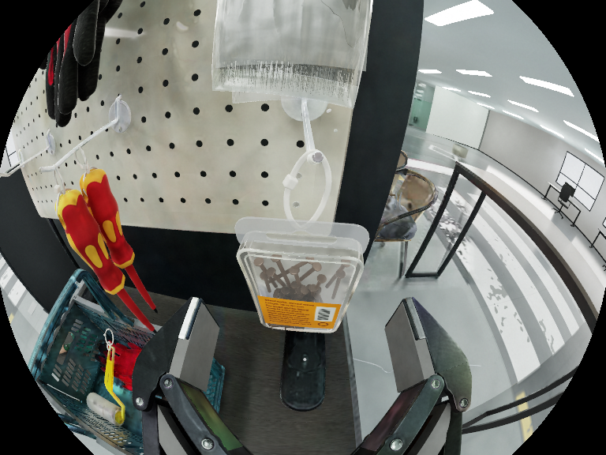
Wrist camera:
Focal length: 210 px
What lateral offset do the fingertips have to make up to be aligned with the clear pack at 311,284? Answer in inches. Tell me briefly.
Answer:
0.2 in to the right.
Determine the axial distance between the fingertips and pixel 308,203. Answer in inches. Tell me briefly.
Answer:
4.3 in.
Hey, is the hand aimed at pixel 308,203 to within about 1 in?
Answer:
yes
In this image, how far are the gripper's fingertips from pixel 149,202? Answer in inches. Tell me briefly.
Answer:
7.9 in in a straight line.
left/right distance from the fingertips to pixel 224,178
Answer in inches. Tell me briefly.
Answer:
2.8 in to the left, roughly.
